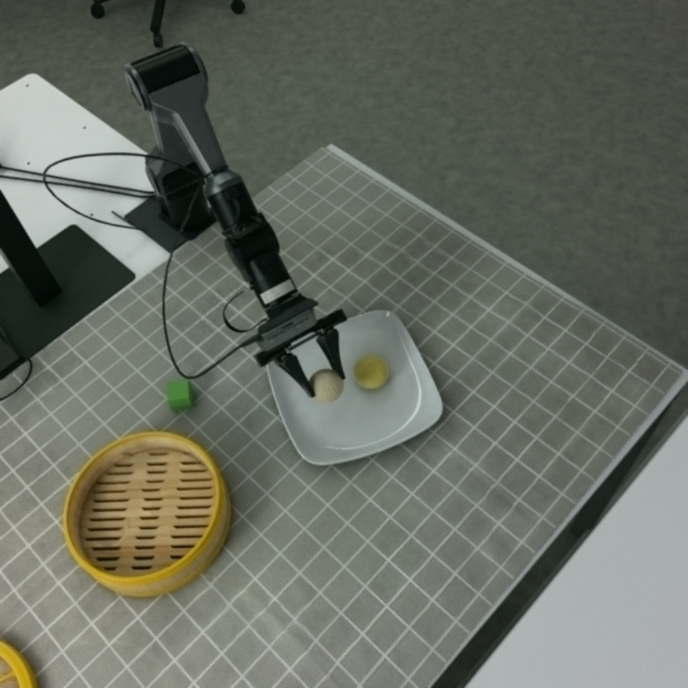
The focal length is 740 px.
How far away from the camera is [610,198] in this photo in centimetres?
236.6

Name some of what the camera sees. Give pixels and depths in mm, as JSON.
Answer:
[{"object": "bamboo steamer basket", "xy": [148, 449], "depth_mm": 1097}, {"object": "yellow steamed bun", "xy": [371, 368], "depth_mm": 1129}, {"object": "white steamed bun", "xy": [325, 379], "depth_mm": 1061}, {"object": "green block", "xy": [178, 392], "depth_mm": 1138}]

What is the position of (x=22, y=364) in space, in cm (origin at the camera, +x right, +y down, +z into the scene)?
(-53.6, 3.4, 123.4)

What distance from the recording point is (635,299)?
2.142m

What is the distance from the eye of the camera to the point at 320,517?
3.446 feet

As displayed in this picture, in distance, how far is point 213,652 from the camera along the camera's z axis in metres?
0.958

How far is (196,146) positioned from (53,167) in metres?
0.638

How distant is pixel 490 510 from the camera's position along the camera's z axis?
1.041 meters

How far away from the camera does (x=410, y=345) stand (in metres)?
1.181

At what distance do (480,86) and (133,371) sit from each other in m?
1.985

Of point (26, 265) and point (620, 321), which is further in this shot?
point (620, 321)

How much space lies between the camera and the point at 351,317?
1.241 metres

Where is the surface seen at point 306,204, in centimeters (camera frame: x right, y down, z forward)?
(-7.0, -26.2, 139.1)

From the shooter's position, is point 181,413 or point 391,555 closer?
point 391,555

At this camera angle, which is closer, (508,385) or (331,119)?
(508,385)

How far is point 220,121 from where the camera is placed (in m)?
2.681

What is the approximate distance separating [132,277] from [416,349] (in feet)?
1.738

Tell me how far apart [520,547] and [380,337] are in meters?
0.392
